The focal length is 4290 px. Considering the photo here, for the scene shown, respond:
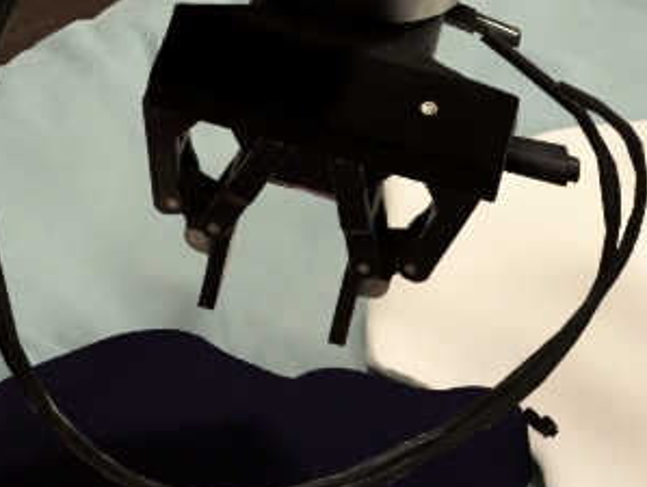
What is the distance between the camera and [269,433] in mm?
1814

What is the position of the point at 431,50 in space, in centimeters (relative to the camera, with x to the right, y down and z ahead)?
(4.1, -7.4, 164.5)

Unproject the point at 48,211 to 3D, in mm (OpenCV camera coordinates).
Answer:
(-130, -15, 2027)

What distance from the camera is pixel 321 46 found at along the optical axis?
1580 mm

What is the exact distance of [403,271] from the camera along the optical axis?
67.17 inches

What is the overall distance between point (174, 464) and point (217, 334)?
198mm

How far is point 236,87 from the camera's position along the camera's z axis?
1566mm

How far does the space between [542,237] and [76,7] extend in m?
1.516

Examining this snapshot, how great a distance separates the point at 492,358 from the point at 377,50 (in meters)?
0.400

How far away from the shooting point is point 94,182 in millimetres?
2044

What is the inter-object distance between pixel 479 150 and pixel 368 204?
5.61 inches

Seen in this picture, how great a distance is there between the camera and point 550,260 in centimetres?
198.6

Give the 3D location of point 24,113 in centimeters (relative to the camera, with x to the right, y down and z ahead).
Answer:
(-14.5, -6.3, 209.0)

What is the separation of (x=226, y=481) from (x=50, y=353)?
20.0cm

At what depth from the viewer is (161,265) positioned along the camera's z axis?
2005 millimetres

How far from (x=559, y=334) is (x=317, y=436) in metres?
0.229

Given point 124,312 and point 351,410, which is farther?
point 124,312

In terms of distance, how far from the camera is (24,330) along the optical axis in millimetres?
1959

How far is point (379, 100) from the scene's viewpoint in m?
1.569
